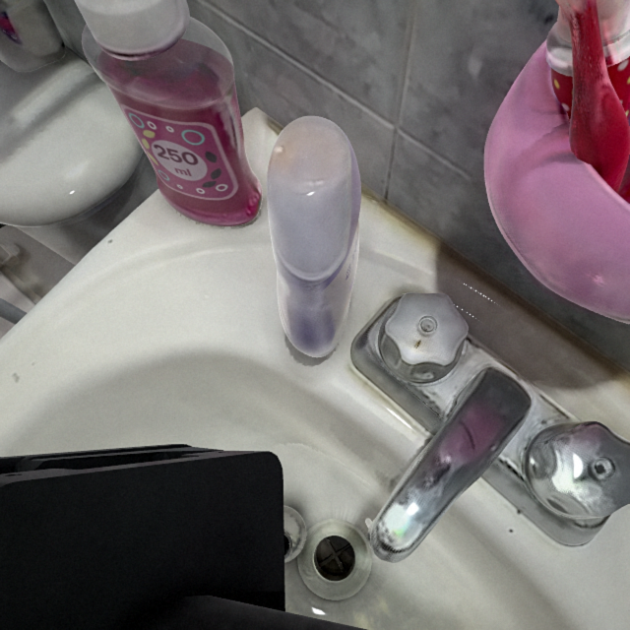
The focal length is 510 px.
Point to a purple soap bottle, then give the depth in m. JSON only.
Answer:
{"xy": [318, 150], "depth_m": 0.176}

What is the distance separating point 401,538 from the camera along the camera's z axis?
0.721ft

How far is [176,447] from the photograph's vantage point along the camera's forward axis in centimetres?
12.5

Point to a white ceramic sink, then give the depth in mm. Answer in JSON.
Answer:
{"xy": [331, 550], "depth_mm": 431}

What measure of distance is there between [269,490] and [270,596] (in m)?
0.021

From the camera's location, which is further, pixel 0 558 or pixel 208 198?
pixel 208 198

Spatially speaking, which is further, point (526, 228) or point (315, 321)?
point (315, 321)

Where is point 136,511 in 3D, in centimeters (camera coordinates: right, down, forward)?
(-2.9, 3.2, 8.2)

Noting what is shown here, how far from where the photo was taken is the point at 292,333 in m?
0.259

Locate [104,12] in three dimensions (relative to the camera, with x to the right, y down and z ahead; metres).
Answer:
(-0.081, -0.116, 0.195)

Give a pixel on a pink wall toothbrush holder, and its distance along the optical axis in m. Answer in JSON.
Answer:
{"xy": [586, 252], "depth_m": 0.166}

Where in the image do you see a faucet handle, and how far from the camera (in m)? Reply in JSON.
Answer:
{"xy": [424, 319], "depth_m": 0.259}

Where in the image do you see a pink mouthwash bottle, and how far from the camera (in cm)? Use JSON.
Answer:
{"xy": [181, 131], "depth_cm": 25.7}

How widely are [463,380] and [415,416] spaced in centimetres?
3.5

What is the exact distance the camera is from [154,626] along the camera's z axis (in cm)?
7.7

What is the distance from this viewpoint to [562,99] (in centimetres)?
15.1

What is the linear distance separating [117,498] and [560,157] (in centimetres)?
15.3

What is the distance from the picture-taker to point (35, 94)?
0.518 metres

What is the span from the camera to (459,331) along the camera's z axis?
0.839 ft

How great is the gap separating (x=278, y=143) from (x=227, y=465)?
120 millimetres

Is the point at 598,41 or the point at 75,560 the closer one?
the point at 75,560

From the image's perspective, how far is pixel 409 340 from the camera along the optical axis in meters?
0.255
